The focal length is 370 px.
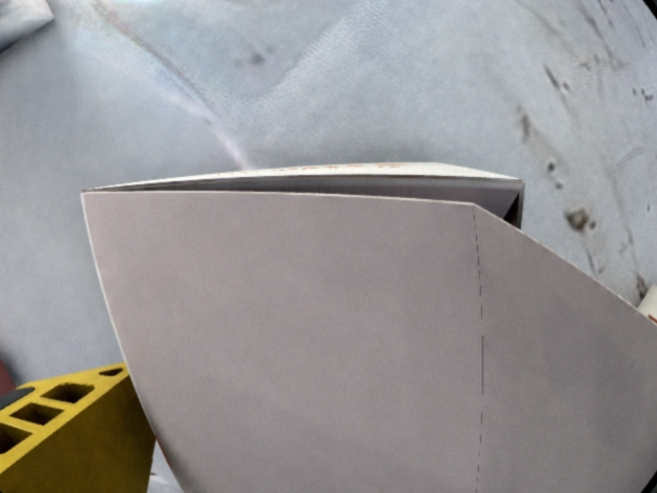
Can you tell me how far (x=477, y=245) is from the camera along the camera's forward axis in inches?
1.07

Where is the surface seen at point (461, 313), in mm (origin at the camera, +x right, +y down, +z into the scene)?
(11, 5, 29)

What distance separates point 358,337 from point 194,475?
0.065 meters

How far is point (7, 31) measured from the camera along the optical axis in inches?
3.16

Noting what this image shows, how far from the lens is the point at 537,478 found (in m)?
0.028

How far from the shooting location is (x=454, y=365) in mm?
30

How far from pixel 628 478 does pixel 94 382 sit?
0.099 m

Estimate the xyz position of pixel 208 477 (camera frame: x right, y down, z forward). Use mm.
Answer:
(-25, 48, 64)

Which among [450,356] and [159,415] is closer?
[450,356]

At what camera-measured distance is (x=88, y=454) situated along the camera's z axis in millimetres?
56

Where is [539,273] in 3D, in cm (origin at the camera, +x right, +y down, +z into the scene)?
(1.6, 0.2, 2.5)

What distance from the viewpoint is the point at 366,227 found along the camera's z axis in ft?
0.103

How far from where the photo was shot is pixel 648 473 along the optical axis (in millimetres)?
22

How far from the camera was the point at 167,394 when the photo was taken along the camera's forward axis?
2.35 inches

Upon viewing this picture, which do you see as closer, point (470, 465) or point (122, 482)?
point (470, 465)

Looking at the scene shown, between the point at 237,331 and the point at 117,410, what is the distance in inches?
2.10

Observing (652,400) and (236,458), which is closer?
(652,400)

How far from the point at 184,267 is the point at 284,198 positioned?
20 mm

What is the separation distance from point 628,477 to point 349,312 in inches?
1.41

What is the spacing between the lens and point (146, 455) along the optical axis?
79 mm

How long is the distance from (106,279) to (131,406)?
0.038 m
